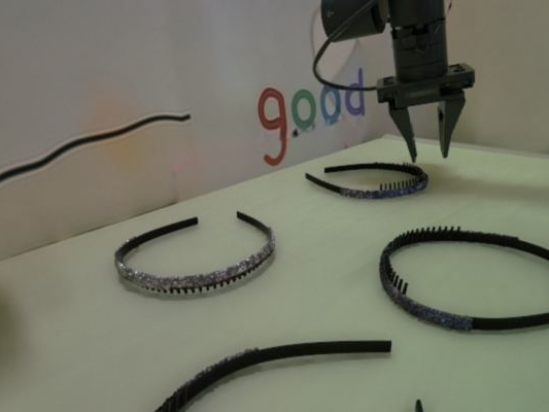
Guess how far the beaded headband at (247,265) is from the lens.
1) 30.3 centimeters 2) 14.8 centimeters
1)
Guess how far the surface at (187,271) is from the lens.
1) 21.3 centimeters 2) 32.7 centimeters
2)
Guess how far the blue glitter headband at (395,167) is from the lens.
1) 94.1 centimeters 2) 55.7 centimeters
2)
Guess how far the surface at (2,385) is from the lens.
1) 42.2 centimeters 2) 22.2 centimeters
2)
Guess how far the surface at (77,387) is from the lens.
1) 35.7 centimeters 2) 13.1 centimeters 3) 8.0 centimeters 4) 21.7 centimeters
4)
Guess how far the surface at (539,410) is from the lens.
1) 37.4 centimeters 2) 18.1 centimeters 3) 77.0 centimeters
2)
